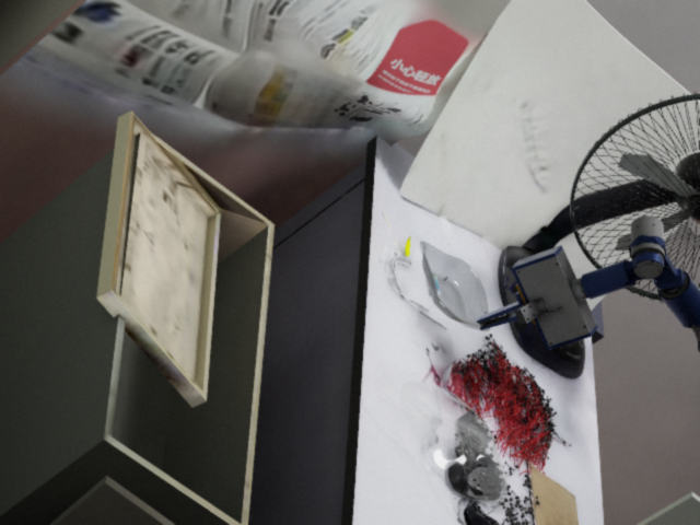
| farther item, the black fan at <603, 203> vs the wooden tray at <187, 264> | the black fan |
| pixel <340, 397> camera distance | 3.39 m |
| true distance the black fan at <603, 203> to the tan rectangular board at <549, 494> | 0.60 m |
